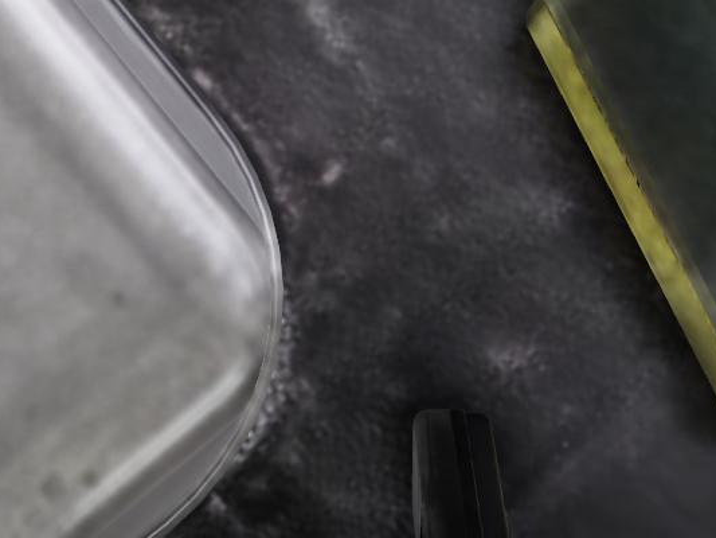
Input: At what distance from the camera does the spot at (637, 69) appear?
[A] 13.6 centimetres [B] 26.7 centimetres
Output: A
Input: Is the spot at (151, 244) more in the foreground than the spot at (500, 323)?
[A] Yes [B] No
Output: B
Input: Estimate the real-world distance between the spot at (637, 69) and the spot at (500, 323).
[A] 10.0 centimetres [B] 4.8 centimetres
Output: B
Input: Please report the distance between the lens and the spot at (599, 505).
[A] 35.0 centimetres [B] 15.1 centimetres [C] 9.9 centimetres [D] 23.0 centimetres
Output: B
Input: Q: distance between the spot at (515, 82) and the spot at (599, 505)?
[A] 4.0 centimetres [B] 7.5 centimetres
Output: B
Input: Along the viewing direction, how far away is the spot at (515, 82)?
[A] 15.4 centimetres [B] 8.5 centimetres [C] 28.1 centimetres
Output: A
